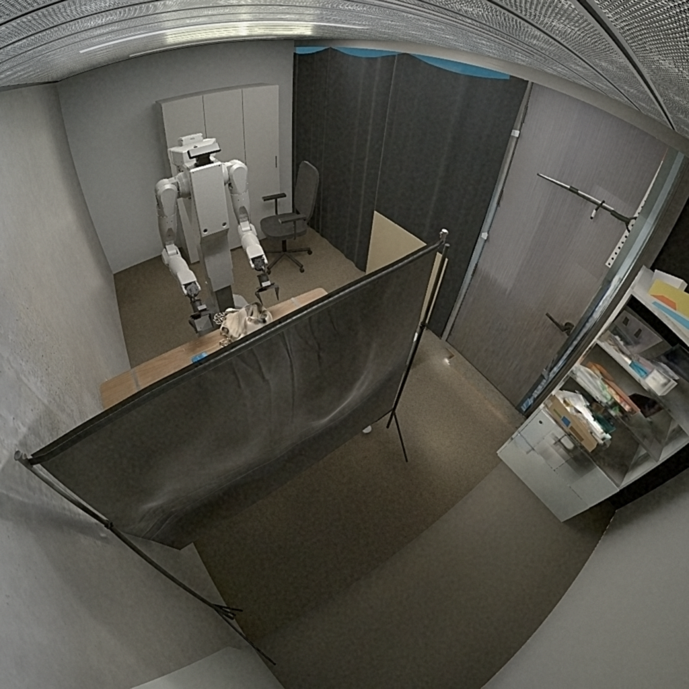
which is nearer, the surface at (588, 324) or the surface at (13, 424) Answer: surface at (13, 424)
Distance from camera: which is greater, the surface at (414, 449) or the surface at (178, 194)? Answer: surface at (414, 449)
What's the distance to the surface at (314, 622) from the camera position? (Unit: centimeters) Just the number. Answer: 157
Give an estimate of the distance between the surface at (588, 324) and the surface at (414, 449). (Unit: centimeters) Just the number. Answer: 150
